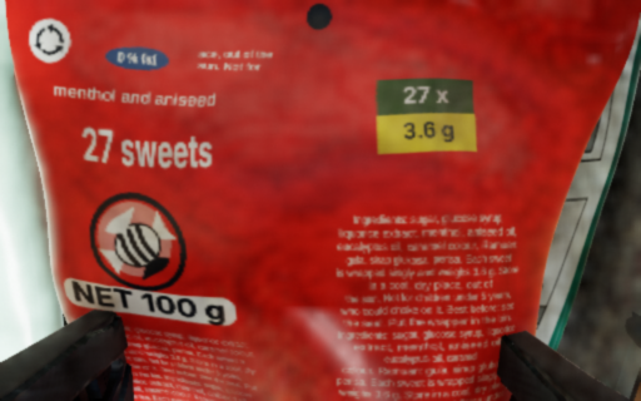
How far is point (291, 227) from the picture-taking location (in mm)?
73

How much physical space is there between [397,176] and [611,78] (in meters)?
0.042

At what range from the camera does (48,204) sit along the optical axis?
0.080m

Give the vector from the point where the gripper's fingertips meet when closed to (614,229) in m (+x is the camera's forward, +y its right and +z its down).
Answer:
(0.017, 0.083, -0.021)

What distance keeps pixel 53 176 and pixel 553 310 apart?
0.406 feet

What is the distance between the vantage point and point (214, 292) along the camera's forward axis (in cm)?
7.6

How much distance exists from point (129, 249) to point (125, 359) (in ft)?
0.087

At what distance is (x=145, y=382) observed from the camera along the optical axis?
8.9 cm

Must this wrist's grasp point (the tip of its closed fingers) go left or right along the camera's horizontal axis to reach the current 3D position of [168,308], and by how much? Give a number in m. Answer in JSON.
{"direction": "left", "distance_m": 0.026}

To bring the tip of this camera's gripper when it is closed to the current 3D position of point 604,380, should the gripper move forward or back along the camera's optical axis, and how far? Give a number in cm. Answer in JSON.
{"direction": "forward", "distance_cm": 2.1}

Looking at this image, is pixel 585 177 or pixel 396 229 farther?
pixel 585 177

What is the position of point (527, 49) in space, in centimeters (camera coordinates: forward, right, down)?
(7.7, 3.8, -2.8)

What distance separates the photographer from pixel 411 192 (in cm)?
7.4

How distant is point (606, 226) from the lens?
4.60 inches

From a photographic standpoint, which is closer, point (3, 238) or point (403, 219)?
point (403, 219)

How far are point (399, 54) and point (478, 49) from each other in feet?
0.048

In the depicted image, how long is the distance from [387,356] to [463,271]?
2.1 cm

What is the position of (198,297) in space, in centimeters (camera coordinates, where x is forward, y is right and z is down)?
(7.6, -2.2, 1.8)

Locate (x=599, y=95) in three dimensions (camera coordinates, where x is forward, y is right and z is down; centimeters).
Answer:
(7.6, 5.1, -1.9)

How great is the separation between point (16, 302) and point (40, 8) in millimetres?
66

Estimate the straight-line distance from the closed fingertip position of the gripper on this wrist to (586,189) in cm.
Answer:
7.5

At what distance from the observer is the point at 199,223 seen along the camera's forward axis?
0.242 feet

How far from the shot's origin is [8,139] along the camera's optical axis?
0.089 m

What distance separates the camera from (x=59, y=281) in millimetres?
83
